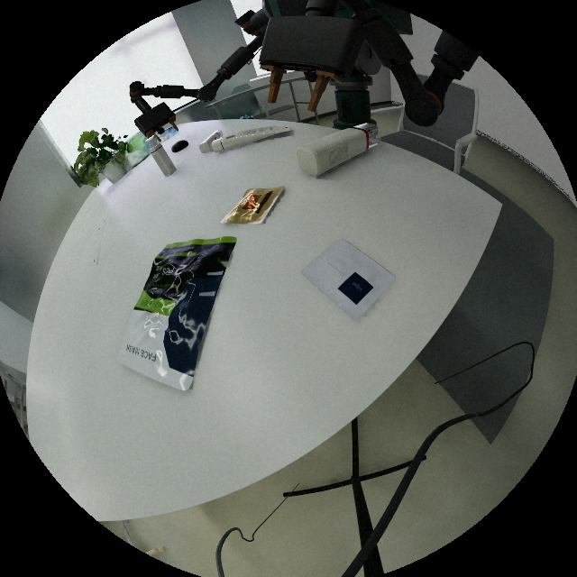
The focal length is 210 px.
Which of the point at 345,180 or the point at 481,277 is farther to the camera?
the point at 481,277

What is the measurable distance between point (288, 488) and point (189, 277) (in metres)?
0.93

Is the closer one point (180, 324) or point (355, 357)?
point (355, 357)

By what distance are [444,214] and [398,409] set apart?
0.80 meters

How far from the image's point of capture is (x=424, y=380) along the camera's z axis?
68.6 cm

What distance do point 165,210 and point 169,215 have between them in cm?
3.2

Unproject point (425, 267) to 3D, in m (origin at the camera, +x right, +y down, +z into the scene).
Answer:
(0.117, -0.018, 0.151)

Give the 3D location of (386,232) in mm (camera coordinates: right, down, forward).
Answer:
(93, -54, 178)

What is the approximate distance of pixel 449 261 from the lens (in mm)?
148

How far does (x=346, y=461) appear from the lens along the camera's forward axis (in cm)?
60.1

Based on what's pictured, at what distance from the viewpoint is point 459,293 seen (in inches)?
5.19

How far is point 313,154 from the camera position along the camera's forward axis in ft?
0.70

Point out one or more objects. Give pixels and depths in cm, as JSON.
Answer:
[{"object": "small white sample packet", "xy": [343, 270], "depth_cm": 16.4}, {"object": "face mask packet", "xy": [195, 281], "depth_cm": 18.8}, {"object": "gold sachet", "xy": [251, 202], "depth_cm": 23.5}, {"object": "white squeeze tube", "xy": [270, 131], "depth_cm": 35.5}, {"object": "potted green plant", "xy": [96, 162], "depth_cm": 52.1}]

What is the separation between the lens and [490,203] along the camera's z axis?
0.550ft

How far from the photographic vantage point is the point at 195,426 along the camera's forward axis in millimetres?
126

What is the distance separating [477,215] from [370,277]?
0.18 metres

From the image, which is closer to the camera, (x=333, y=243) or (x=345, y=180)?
(x=333, y=243)

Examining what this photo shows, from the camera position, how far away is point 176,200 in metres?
0.32
